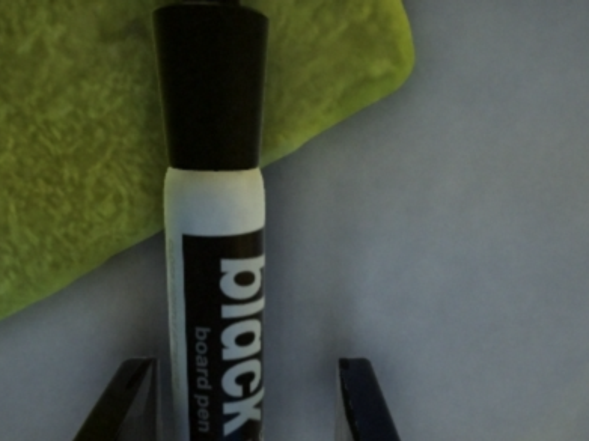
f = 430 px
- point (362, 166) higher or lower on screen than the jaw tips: Higher
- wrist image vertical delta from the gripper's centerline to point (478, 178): Up 4 centimetres
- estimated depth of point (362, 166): 9 centimetres
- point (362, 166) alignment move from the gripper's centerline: Right 2 centimetres, up 5 centimetres
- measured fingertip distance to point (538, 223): 7 centimetres
